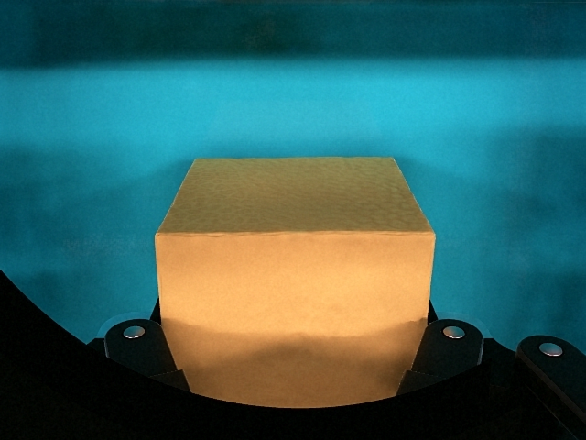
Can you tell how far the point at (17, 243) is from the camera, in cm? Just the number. 21.0
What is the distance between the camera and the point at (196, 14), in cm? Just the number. 18.2
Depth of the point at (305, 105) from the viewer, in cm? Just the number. 19.2
